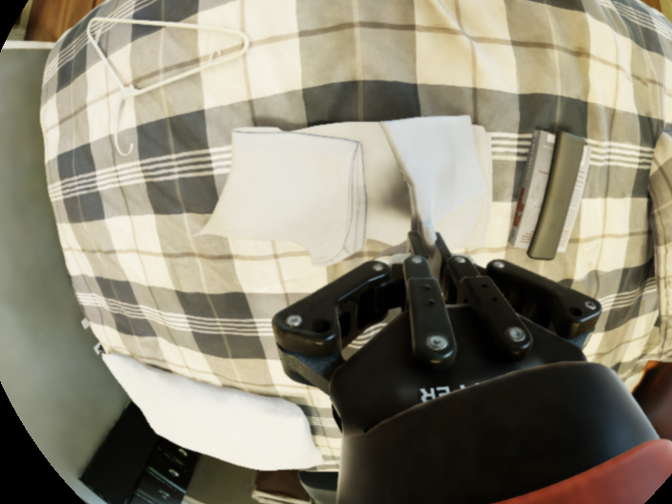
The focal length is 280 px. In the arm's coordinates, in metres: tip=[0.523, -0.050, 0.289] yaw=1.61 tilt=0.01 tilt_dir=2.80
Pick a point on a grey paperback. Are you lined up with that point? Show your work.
Grey paperback: at (528, 214)
Spot straight below the gripper: (398, 182)
Gap right in the image ≈ 0.191 m
Gap up in the image ≈ -0.037 m
Image right, in the arm's axes = (cos(yaw), sin(yaw)) = (cos(1.61), sin(1.61)) = (-0.039, 0.999)
Image up, in the arm's axes = (-sin(yaw), cos(yaw)) = (-0.999, -0.039)
Move = gap right · image right + gap up · image up = 0.191 · (-0.039, 0.999) + (-0.037) · (-0.999, -0.039) = (0.030, 0.192) m
New position = tip + move = (0.523, -0.050) + (0.030, 0.192) = (0.553, 0.142) m
Length of the move = √(0.030² + 0.192²) = 0.194 m
Lined up (within 0.02 m)? 0.194 ≥ 0.02, so no
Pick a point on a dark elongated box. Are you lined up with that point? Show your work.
Dark elongated box: at (571, 161)
Spot straight below the gripper: (398, 182)
Gap right in the image ≈ 0.240 m
Gap up in the image ≈ 0.047 m
Image right, in the arm's axes = (cos(yaw), sin(yaw)) = (cos(1.61), sin(1.61)) = (-0.039, 0.999)
Image up, in the arm's axes = (-sin(yaw), cos(yaw)) = (-0.999, -0.039)
Move = gap right · image right + gap up · image up = 0.240 · (-0.039, 0.999) + 0.047 · (-0.999, -0.039) = (-0.056, 0.238) m
New position = tip + move = (0.523, -0.050) + (-0.056, 0.238) = (0.467, 0.188) m
Length of the move = √((-0.056)² + 0.238²) = 0.244 m
Lined up (within 0.02 m)? 0.244 ≥ 0.02, so no
